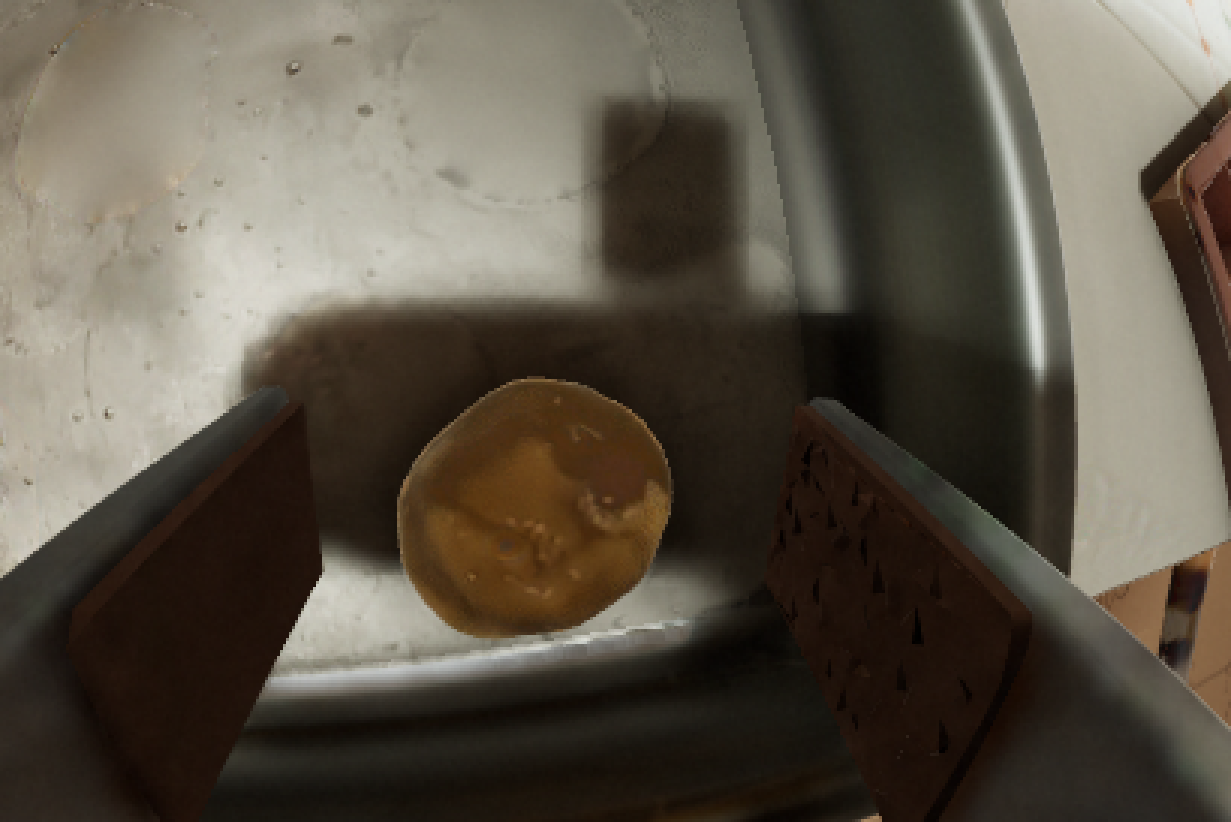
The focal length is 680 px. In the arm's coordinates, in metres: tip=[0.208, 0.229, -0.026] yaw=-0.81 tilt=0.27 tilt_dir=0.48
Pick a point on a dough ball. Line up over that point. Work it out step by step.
Dough ball: at (519, 522)
Where the gripper would land: (539, 478)
Error right in the image ≈ -0.003 m
Error up in the image ≈ -0.006 m
Image right, in the arm's axes = (cos(yaw), sin(yaw)) = (cos(-0.81), sin(-0.81)) = (0.689, -0.724)
Image up, in the arm's axes = (-sin(yaw), cos(yaw)) = (0.724, 0.689)
Move = error right × image right + error up × image up = -0.003 × (0.689, -0.724) + (-0.006) × (0.724, 0.689) = (-0.006, -0.002) m
New position = tip + move = (0.208, 0.229) + (-0.006, -0.002) = (0.202, 0.227) m
Distance to move = √((-0.006)² + (-0.002)²) = 0.006 m
Lined up before moving (within 0.02 m)? 0.006 < 0.02, so yes
